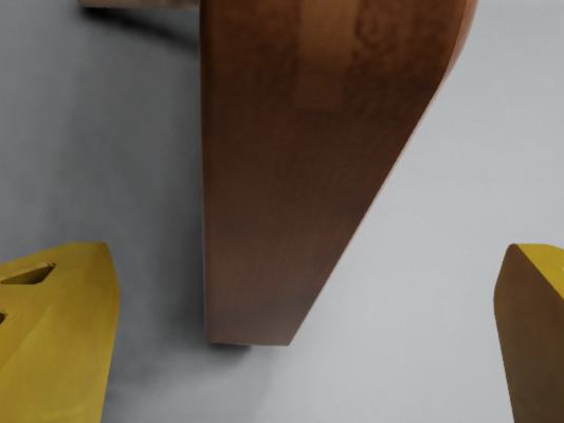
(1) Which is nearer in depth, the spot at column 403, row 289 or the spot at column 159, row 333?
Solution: the spot at column 159, row 333
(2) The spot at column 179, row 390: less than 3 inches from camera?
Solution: nope
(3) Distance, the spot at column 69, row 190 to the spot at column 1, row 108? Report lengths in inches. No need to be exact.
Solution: 1 inch
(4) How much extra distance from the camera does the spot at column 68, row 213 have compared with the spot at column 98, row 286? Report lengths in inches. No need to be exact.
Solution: 2 inches
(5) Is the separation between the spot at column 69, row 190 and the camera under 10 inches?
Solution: yep
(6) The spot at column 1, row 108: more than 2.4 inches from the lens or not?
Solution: yep
